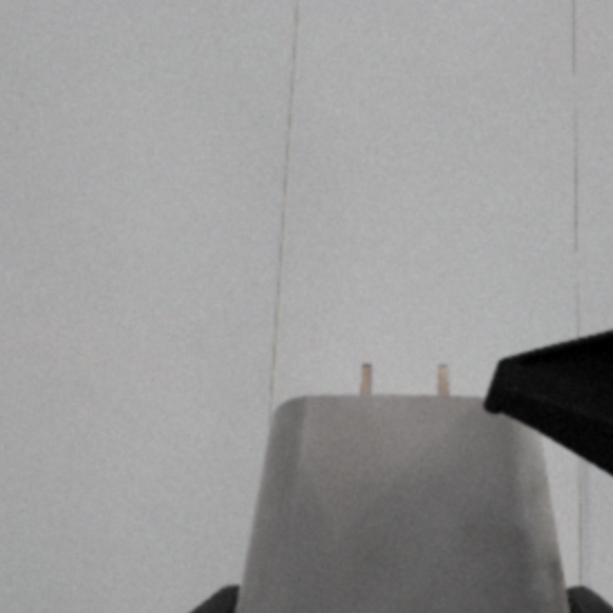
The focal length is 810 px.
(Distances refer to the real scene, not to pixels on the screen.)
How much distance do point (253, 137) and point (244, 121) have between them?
0.02 metres

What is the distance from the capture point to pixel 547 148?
1.04 m

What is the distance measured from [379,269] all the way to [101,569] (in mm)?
405

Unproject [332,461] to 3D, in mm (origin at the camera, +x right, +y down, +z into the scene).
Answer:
(4, 20, 109)

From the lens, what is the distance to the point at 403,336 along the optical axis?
0.91 metres

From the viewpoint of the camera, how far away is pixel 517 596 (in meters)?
0.09

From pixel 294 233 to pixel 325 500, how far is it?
2.536 feet

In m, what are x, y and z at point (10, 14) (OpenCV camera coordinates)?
(-0.271, -0.273, 0.782)

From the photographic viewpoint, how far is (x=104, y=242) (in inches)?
31.08

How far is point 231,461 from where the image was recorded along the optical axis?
811 millimetres

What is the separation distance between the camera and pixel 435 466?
106mm

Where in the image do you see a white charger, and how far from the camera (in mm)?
[399,529], 100 mm

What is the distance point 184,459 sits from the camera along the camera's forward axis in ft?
2.60

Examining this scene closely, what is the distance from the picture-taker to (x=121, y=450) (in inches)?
30.39

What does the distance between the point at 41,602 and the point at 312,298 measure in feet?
1.21
